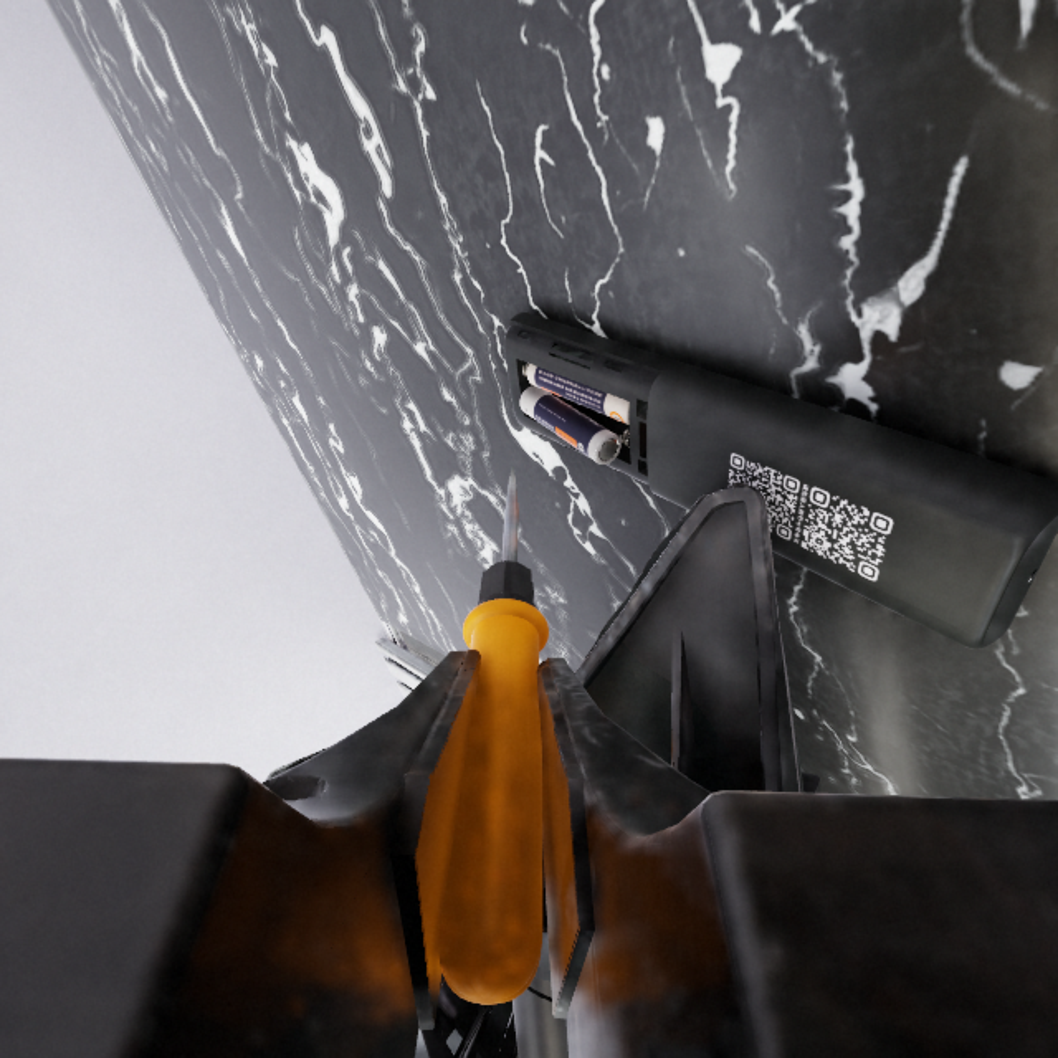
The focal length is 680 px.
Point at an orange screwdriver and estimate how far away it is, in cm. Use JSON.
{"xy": [495, 786], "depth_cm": 11.6}
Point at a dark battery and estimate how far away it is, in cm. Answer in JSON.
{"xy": [549, 417], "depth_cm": 21.2}
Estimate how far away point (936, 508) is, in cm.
13.3
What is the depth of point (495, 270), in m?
0.220
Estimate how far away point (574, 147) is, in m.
0.171
